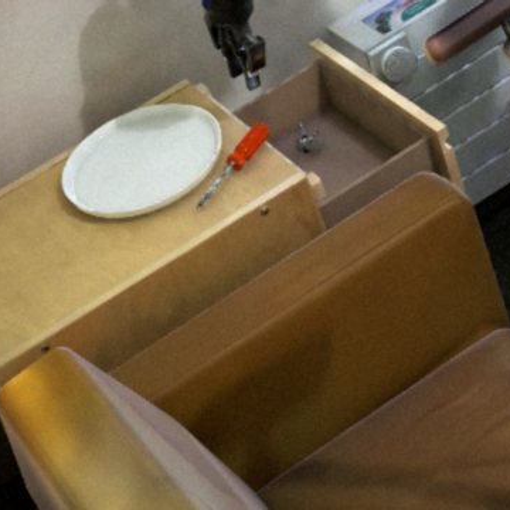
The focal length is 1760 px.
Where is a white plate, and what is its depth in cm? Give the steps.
Pixel: (140, 140)
Edge pixels: (68, 198), (217, 123)
Size in the image = sqrt((217 - 68)^2 + (198 - 123)^2) = 167 px
Real size ≈ 26.2 cm
Distance = focal length * real size / size in the image = 1760 * 26.2 / 167 = 276.1 cm
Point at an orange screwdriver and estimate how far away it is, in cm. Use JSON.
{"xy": [259, 132], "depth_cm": 268.2}
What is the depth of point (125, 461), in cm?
208.4
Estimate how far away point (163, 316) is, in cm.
259.3
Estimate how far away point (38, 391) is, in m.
2.229
